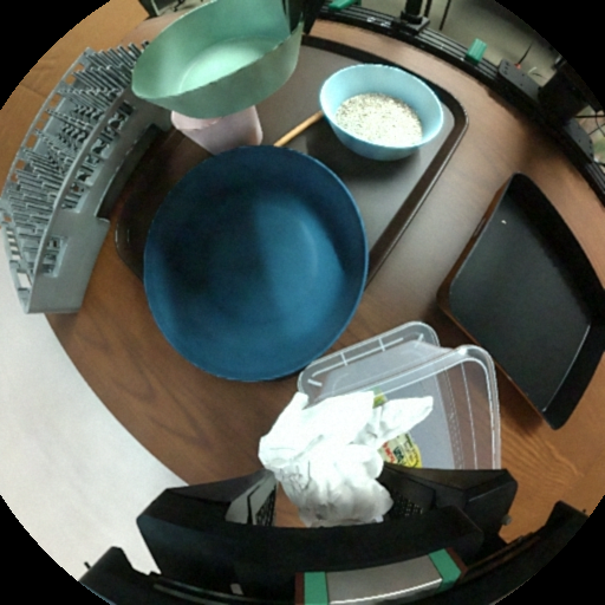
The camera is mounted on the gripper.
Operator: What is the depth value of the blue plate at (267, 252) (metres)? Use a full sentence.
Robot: The range from the camera to the blue plate at (267, 252) is 0.231 meters.
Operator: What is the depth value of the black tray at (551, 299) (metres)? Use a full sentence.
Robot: The range from the camera to the black tray at (551, 299) is 0.192 meters.
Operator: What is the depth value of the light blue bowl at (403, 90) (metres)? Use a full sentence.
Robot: The range from the camera to the light blue bowl at (403, 90) is 0.183 meters.
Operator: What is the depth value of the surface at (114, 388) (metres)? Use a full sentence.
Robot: The range from the camera to the surface at (114, 388) is 0.281 meters.
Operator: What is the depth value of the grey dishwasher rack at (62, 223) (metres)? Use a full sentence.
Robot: The range from the camera to the grey dishwasher rack at (62, 223) is 0.192 meters.
